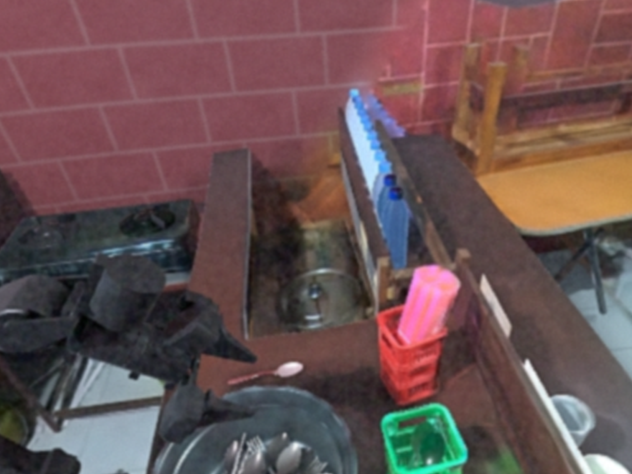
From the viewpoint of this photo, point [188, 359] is 0.49 metres away.
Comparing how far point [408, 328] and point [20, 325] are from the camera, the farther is point [408, 328].
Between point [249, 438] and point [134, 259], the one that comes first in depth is point [134, 259].
